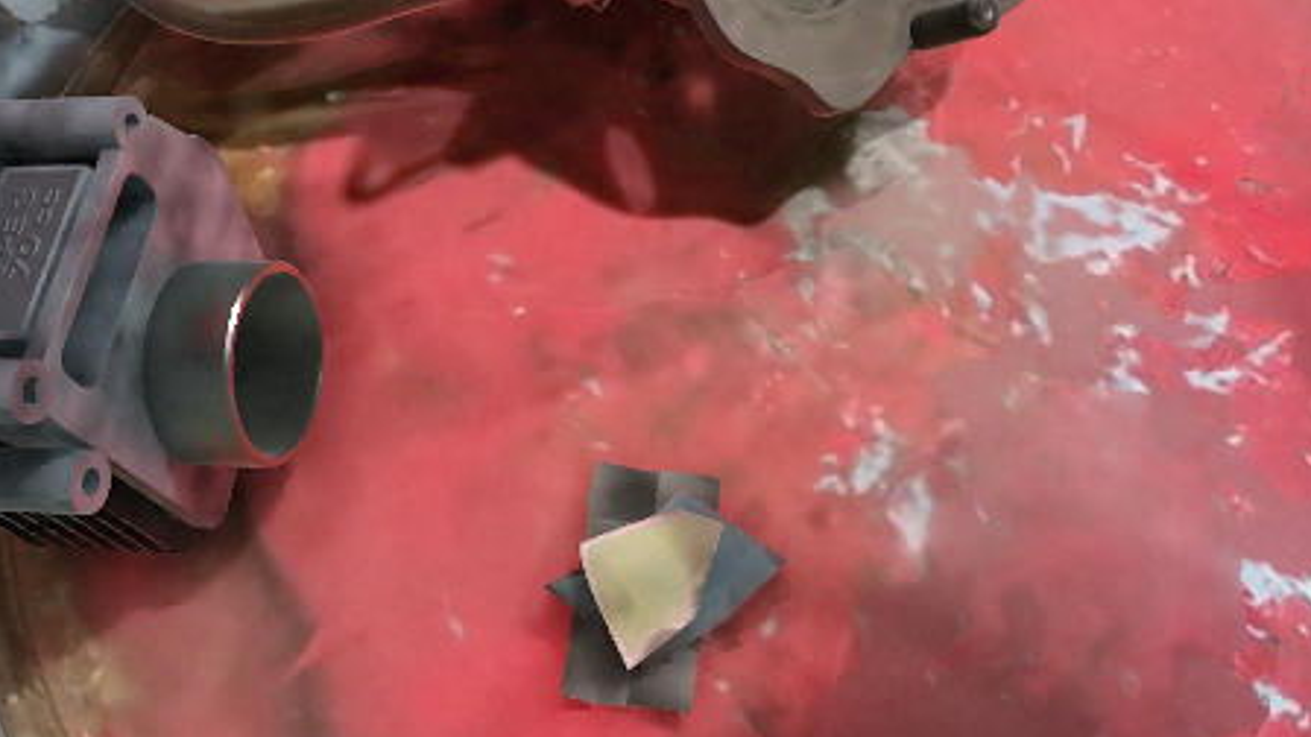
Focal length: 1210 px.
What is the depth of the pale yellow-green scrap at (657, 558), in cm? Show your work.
True size ≈ 3.0 cm
Endpoints: (644, 520), (683, 628)
Apparent size = √((683 − 644)² + (628 − 520)²) = 115 px
Distance = focal length × true size / apparent size = 1210 × 3.0 / 115 = 31.6 cm
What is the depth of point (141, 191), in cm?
31.2
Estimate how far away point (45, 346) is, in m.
0.274
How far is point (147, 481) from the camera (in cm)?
31.0
